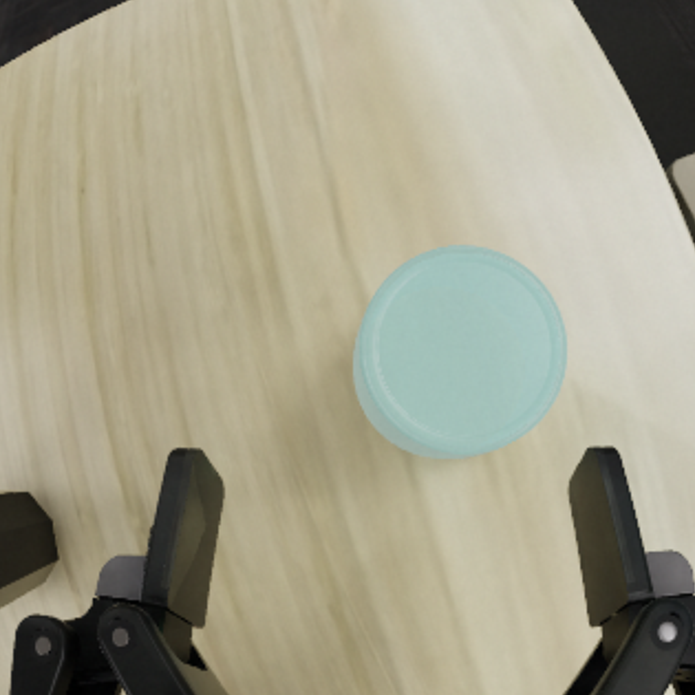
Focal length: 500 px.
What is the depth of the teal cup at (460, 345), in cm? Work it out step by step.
True span ≈ 5.6 cm
Opposite edges: (460, 245), (460, 458)
Span in the image = 458 − 245 = 213 px
Distance from the camera = focal length × true span ÷ span in the image = 500 × 5.6 ÷ 213 = 13.1 cm
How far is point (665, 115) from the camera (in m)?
1.21
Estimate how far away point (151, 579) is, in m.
0.08
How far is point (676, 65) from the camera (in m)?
1.24
